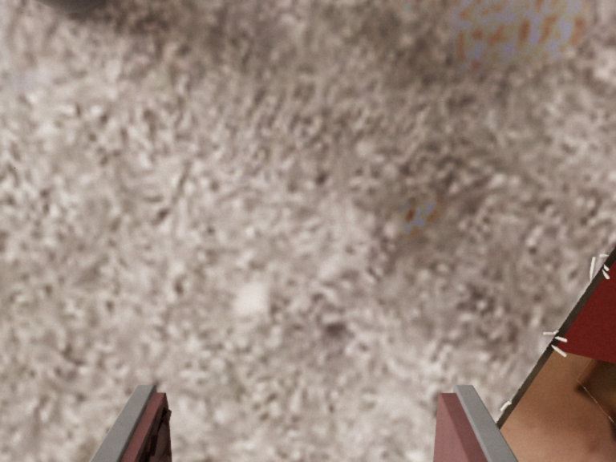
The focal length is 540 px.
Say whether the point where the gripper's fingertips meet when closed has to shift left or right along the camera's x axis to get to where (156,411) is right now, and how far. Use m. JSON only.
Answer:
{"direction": "left", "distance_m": 0.025}

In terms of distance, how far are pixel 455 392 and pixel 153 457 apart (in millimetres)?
53

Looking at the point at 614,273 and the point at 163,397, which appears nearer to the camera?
the point at 163,397

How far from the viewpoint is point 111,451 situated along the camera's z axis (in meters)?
0.081

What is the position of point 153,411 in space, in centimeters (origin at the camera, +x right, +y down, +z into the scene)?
(-2.6, 3.0, 9.2)

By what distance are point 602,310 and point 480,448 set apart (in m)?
0.702

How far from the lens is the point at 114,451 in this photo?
8.1 cm

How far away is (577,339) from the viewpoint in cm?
69.7

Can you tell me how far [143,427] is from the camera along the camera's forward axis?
8.8 centimetres

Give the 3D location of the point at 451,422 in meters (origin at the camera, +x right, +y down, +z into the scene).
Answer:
(0.024, 0.031, 0.089)

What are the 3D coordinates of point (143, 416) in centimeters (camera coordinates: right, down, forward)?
(-2.7, 3.1, 9.0)

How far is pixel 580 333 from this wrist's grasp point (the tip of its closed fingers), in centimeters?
69.6

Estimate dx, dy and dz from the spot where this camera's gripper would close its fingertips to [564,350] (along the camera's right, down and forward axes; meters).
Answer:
(0.330, 0.116, 0.600)

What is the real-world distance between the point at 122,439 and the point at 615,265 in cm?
72.3

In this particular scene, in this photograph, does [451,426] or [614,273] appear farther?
[614,273]

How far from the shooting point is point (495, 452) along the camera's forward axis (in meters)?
0.081

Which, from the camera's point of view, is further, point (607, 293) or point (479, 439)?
point (607, 293)

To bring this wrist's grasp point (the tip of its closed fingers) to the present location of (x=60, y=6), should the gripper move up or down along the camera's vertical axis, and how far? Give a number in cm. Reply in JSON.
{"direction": "up", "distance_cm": 8.8}

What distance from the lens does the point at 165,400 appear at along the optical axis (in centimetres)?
9.8

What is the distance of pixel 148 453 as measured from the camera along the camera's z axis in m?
0.085

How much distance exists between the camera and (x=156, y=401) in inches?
3.72

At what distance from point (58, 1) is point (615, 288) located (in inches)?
28.64

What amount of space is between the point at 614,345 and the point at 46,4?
76.0 centimetres

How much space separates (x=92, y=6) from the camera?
0.419 ft
